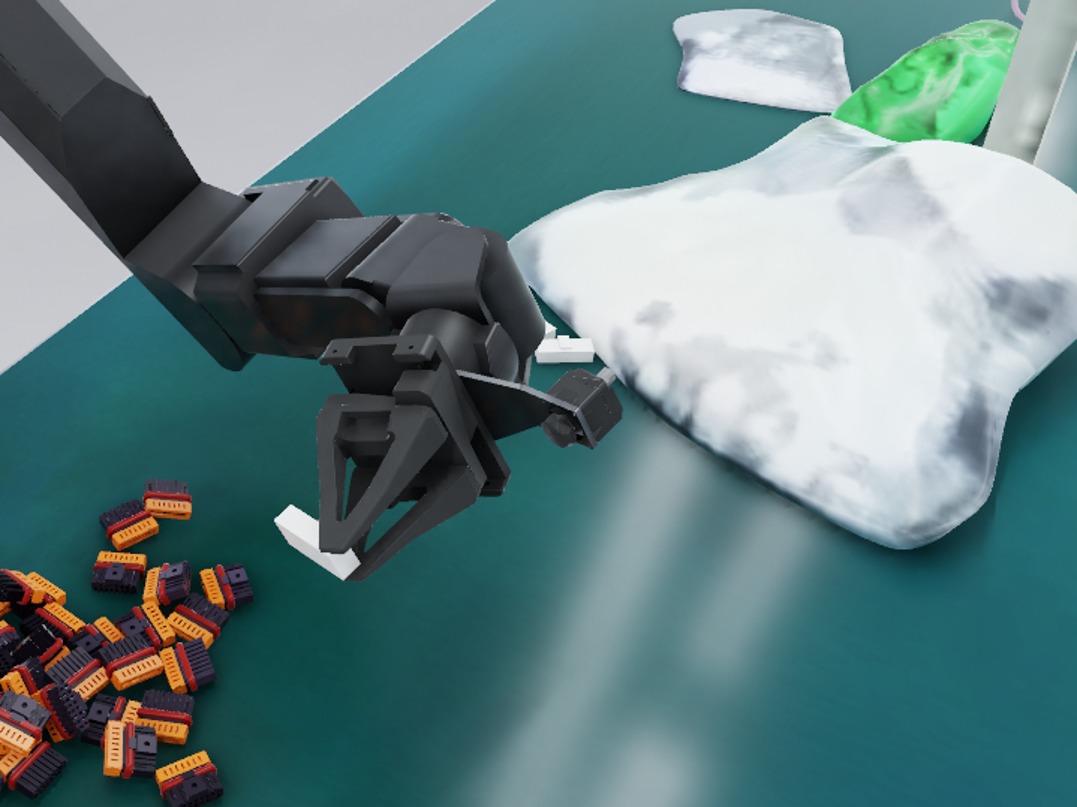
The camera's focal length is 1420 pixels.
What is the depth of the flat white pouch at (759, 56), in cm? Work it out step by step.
True size: about 19.0 cm
Edge pixels: (680, 46), (846, 69)
Apparent size = sqrt((846 - 680)^2 + (69 - 46)^2) = 168 px
Depth = focal length * true size / apparent size = 1420 * 19.0 / 168 = 160.6 cm
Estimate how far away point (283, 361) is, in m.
1.211
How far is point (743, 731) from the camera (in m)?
0.913
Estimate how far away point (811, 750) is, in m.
0.901
